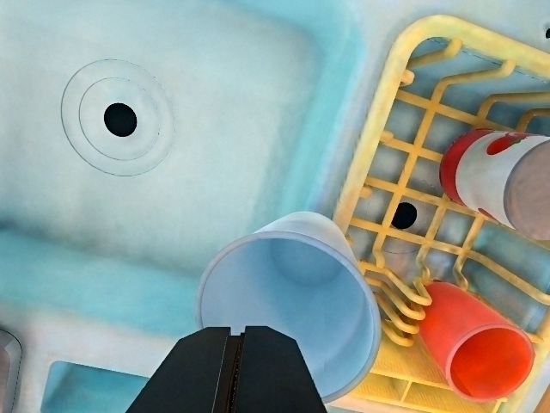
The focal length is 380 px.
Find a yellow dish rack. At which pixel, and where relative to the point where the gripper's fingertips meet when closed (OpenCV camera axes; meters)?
[406, 386], offset (0.075, 0.054, 0.107)

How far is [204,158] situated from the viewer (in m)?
0.22

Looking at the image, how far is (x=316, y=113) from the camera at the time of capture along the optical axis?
19.0 centimetres

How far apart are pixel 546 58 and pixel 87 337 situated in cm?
23.4

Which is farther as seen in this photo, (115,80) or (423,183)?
(423,183)

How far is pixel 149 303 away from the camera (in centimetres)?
19.8

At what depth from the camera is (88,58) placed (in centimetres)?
19.9

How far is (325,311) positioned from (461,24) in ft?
0.41

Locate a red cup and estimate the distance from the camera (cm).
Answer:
(474, 339), 21.5 cm

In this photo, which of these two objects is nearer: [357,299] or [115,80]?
[357,299]

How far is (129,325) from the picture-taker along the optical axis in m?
0.18

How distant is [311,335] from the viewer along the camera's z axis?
13.7 centimetres

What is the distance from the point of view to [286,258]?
172mm

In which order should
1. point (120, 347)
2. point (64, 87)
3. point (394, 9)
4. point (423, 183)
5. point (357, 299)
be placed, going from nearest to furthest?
point (357, 299) < point (394, 9) < point (120, 347) < point (64, 87) < point (423, 183)

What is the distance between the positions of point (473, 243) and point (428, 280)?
4.5 cm

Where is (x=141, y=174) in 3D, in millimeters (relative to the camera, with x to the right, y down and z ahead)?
(-77, -18, 218)

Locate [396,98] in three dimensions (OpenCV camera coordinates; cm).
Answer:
(6.6, -5.9, 20.7)

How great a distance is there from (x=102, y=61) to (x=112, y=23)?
2.0 centimetres

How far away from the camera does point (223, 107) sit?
0.695ft
